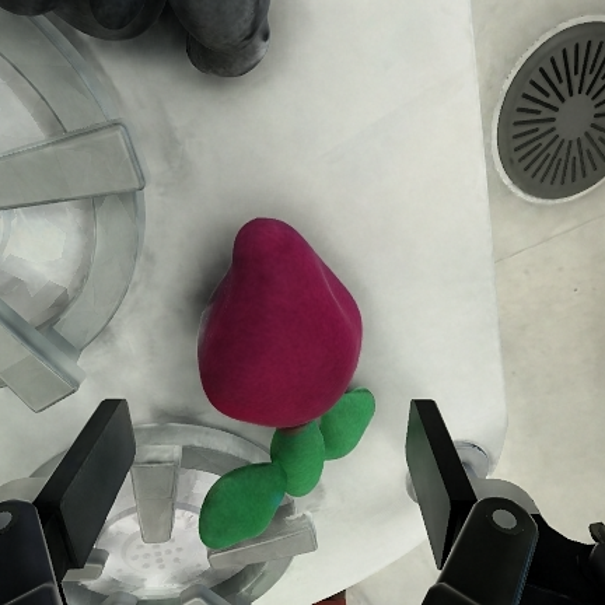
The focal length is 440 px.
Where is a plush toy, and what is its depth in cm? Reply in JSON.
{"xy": [252, 318], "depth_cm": 12.4}
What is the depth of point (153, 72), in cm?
12.9
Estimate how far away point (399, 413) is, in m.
0.206
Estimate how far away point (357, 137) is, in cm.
14.7
